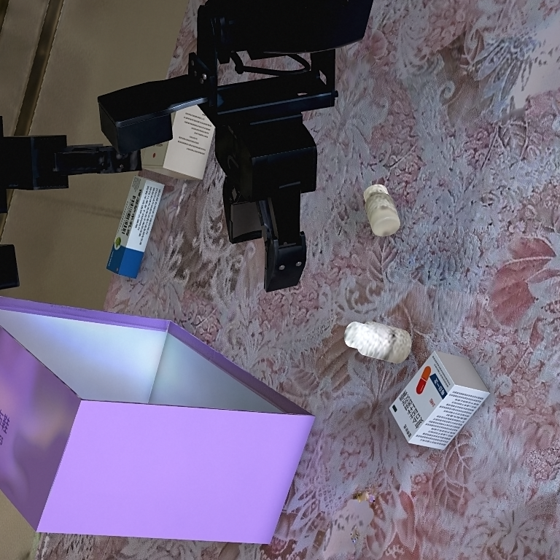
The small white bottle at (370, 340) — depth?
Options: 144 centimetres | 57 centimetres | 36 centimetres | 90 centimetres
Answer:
144 centimetres
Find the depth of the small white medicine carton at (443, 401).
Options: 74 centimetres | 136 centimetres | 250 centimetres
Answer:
136 centimetres
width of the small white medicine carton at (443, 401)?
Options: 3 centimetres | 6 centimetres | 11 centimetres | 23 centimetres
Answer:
6 centimetres
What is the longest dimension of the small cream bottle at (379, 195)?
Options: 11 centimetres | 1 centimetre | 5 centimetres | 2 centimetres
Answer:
5 centimetres
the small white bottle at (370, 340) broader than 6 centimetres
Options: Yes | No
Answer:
No
